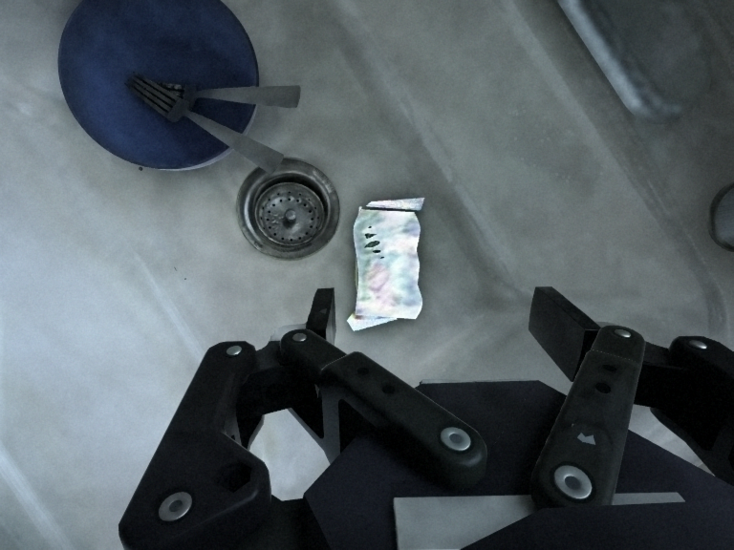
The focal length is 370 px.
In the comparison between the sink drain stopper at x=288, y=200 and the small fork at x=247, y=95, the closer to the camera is the small fork.
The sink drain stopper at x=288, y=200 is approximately three inches in width.
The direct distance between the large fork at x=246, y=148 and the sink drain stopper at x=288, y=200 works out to five inches.
